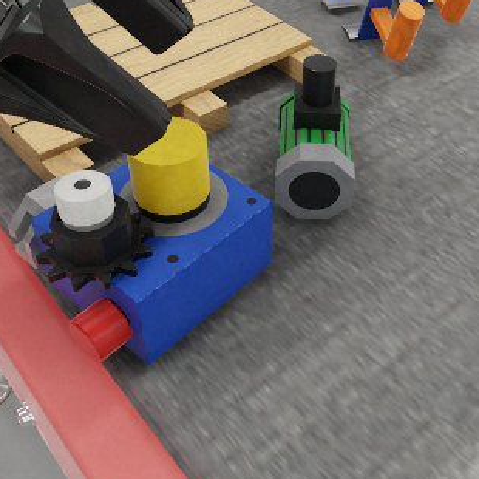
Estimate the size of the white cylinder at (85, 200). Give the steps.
Real size ≈ 3.1 cm
Edges: (79, 170), (91, 229)
Size in pixels = √((91 - 79)² + (229 - 170)²) = 60 px
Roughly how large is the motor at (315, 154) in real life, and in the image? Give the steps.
Real size ≈ 11.0 cm
Edges: (315, 54), (315, 219)
Size in pixels = 219 - 54 = 165 px
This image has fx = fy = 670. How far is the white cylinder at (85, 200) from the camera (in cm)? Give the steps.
Depth = focal length × real size / size in pixels = 670 × 3.1 / 60 = 34.6 cm
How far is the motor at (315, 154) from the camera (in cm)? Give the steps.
Depth = focal length × real size / size in pixels = 670 × 11.0 / 165 = 44.7 cm
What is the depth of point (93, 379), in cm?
36.4
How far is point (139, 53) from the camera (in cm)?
54.8
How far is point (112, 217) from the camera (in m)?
0.336
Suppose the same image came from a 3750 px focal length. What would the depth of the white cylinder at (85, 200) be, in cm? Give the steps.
Depth = focal length × real size / size in pixels = 3750 × 3.1 / 60 = 193.8 cm
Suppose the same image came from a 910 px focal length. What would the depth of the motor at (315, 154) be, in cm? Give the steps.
Depth = focal length × real size / size in pixels = 910 × 11.0 / 165 = 60.7 cm
